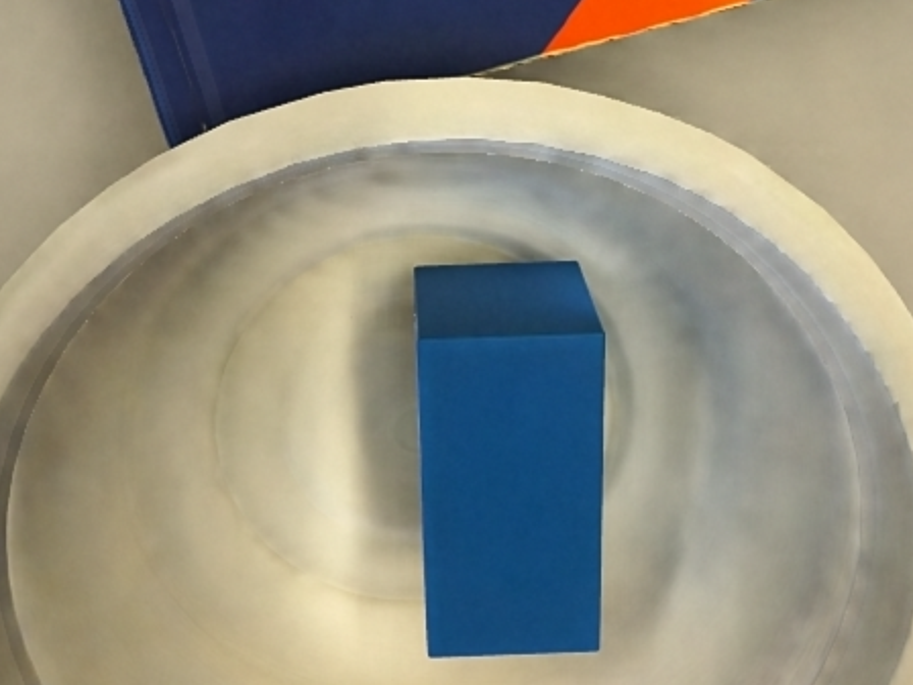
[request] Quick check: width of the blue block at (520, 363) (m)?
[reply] Approx. 0.030 meters.
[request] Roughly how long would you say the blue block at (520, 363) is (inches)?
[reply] Approx. 2.6 inches.
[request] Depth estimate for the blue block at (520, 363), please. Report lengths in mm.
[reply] Approx. 202 millimeters.
